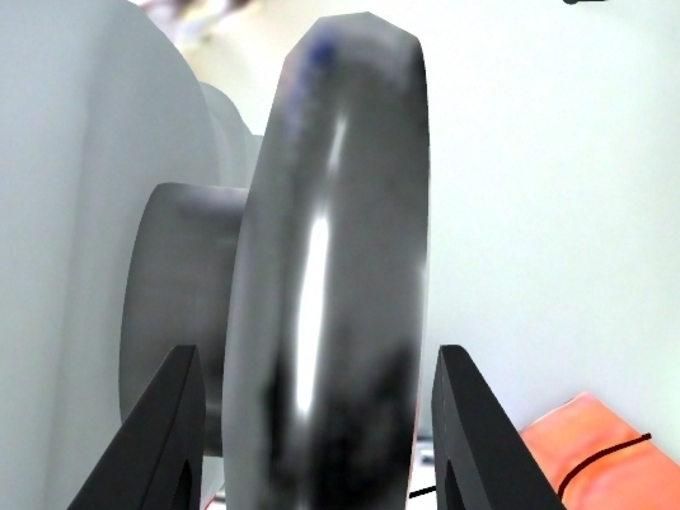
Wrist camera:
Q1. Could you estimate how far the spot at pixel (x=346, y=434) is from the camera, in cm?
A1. 11.3 centimeters

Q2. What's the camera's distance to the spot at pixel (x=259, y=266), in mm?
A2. 122 millimeters

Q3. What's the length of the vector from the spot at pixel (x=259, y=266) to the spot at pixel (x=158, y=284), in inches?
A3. 1.5 inches

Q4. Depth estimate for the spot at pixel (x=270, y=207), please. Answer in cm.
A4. 12.4 centimeters

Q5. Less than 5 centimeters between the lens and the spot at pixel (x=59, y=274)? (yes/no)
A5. no

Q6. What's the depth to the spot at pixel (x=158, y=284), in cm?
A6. 15.2 centimeters

